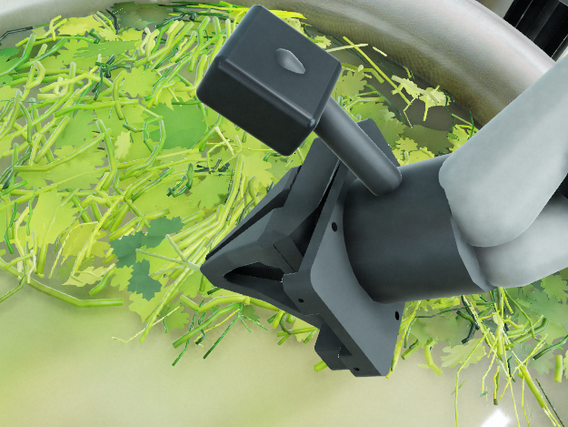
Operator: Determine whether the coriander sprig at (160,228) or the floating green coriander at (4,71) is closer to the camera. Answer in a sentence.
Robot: Comparing the coriander sprig at (160,228) and the floating green coriander at (4,71), the smaller distance from the camera belongs to the coriander sprig.
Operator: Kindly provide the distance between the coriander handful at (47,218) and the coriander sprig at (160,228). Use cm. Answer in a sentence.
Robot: The direct distance between the coriander handful at (47,218) and the coriander sprig at (160,228) works out to 11.1 cm.
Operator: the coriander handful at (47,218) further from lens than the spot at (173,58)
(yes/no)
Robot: No
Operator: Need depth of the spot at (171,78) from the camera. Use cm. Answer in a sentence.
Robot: Along the camera's viewing axis, the spot at (171,78) is 48.5 cm out.
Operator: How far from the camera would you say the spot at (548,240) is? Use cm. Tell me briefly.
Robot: The spot at (548,240) is at a depth of 23.1 cm.
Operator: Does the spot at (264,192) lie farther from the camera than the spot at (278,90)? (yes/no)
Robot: Yes
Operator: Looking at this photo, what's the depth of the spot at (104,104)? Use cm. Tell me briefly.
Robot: The camera depth at the spot at (104,104) is 46.3 cm.
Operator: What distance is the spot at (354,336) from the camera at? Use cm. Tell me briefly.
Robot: The depth of the spot at (354,336) is 24.3 cm.
